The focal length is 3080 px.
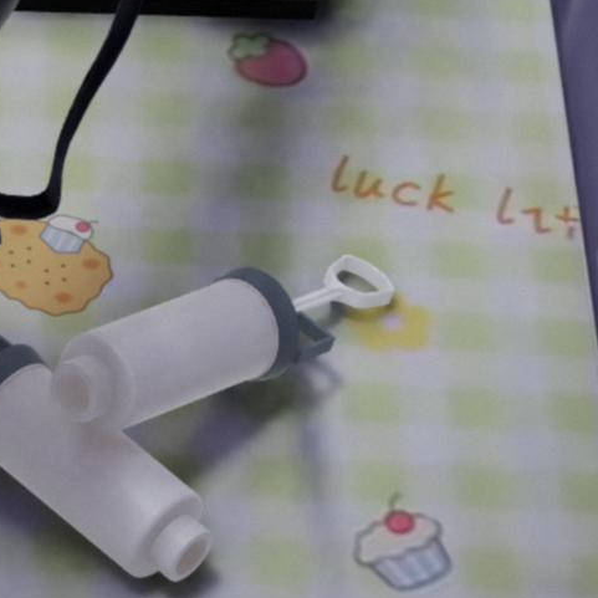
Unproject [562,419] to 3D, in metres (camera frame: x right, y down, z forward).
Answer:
(0.120, 0.055, 1.399)

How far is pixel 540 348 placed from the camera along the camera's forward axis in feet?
4.683

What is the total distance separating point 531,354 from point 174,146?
0.680 feet

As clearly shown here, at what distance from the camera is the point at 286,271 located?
1443 mm

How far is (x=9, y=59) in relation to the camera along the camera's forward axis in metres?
1.522

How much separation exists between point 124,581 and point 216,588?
0.129 ft

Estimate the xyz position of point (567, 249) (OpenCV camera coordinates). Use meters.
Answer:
(0.129, -0.024, 1.474)

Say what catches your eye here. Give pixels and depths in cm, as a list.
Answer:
- white cylinder (77, 466): 129.4 cm

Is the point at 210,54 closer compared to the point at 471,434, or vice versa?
the point at 471,434

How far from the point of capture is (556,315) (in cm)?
144.3

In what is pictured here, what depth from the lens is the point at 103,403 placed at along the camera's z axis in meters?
1.279

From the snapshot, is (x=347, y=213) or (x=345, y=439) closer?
(x=345, y=439)

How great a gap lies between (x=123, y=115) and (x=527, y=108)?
0.204 metres

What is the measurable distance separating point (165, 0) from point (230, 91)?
2.50 inches

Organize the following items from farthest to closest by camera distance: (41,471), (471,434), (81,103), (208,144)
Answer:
1. (208,144)
2. (471,434)
3. (41,471)
4. (81,103)

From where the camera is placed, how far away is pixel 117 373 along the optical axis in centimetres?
128.1

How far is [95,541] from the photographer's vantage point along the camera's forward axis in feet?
4.257

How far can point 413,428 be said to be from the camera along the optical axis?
4.544 ft
